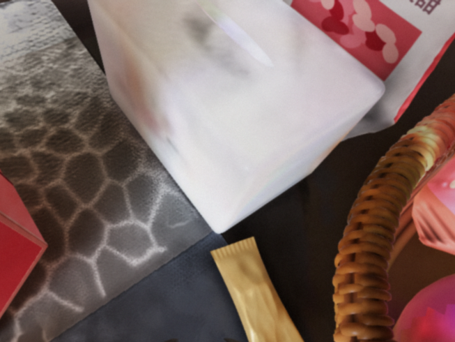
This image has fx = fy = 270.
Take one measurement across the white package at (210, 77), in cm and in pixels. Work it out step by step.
Actual span ≈ 13.2 cm
Edge pixels: (139, 132), (296, 12)
Span in the image = sqrt((296 - 139)^2 + (132 - 12)^2) = 198 px
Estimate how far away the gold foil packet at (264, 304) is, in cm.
17.2
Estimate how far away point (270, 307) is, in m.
0.167
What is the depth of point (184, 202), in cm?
21.1
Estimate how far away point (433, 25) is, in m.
0.125
